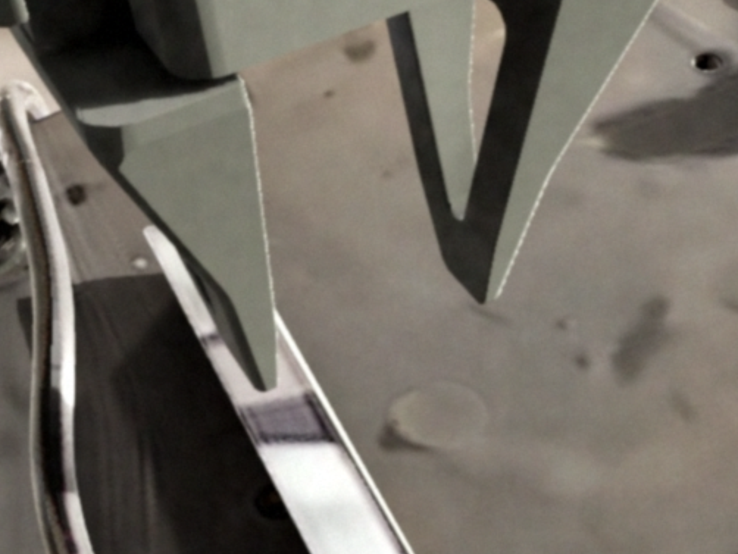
Q: depth from camera for point [168, 388]
(A) 170 millimetres
(B) 354 millimetres
(C) 741 millimetres
A: B
Q: depth from camera for the thin curved tube at [56, 415]
(A) 152 millimetres
(B) 216 millimetres
(C) 307 millimetres
A: C
Q: depth from camera for point [102, 360]
(A) 360 millimetres
(B) 534 millimetres
A: A
Q: depth from camera for point [731, 404]
(A) 225 millimetres
(B) 144 millimetres
(C) 92 millimetres
(D) 351 millimetres
A: D
Q: depth from camera for point [662, 130]
(A) 412 millimetres
(B) 670 millimetres
A: A
Q: depth from camera for point [122, 525]
(A) 156 millimetres
(B) 329 millimetres
A: B
Q: what is distance of point [709, 465] to the camera
(A) 340 millimetres
(B) 1815 millimetres
(C) 1038 millimetres
(D) 594 millimetres
A: A
Q: From where this photo was taken, how far away is point [219, 485]?
(A) 336 millimetres
(B) 194 millimetres
A: A
